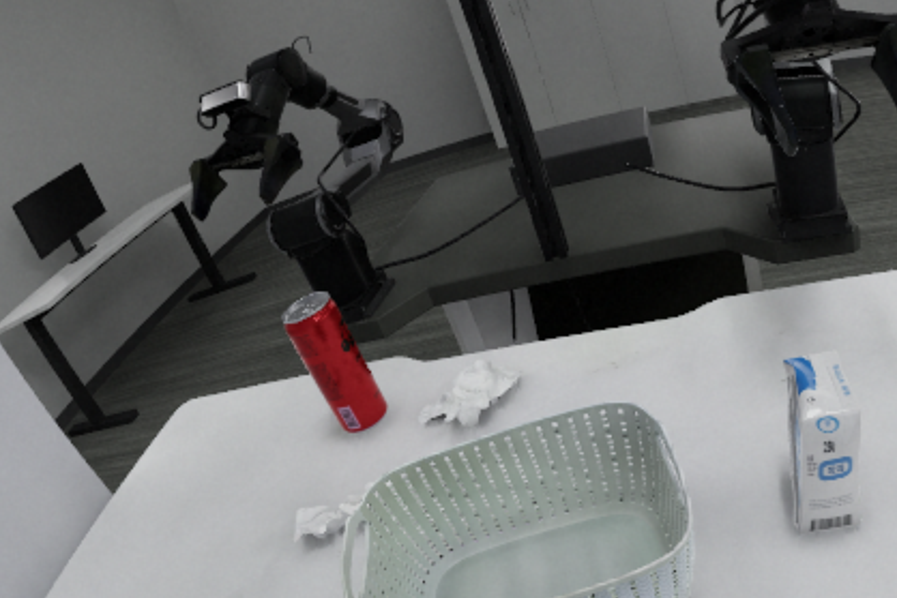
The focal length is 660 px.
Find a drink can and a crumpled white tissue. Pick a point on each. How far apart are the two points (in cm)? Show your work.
Drink can: at (357, 393), depth ≈ 64.5 cm
Crumpled white tissue: at (507, 380), depth ≈ 64.8 cm
Offset in the image plane ≈ 15.3 cm
Depth offset = 64.8 − 64.5 = 0.3 cm
Total distance = √(offset in the image plane² + depth offset²) = √(15.3² + 0.3²) = 15.3 cm
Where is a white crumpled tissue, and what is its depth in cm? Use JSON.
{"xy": [466, 401], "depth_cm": 62.3}
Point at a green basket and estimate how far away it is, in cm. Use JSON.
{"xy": [619, 564], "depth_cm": 44.1}
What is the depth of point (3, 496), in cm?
57.4
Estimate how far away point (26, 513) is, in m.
0.603
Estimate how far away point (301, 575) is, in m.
0.525
